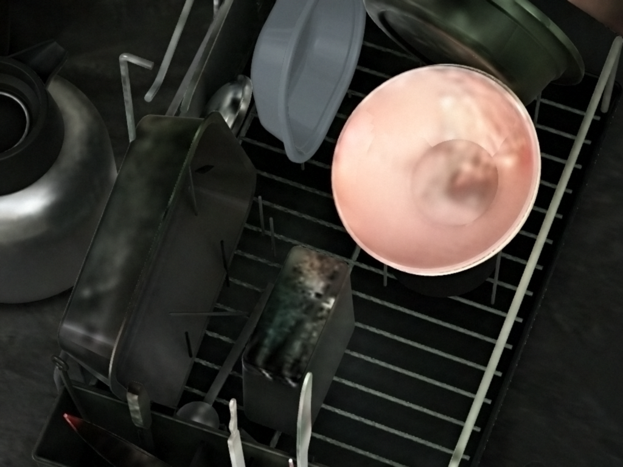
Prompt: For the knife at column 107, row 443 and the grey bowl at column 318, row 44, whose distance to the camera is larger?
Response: grey bowl

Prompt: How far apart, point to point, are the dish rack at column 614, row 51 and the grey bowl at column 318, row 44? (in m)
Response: 0.24

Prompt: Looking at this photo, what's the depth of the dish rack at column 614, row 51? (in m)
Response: 1.40

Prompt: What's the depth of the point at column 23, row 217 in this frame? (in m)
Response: 1.39

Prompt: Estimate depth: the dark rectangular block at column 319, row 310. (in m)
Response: 1.32

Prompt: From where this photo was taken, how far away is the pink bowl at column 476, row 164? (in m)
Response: 1.37

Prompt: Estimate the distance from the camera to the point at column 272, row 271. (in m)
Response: 1.47

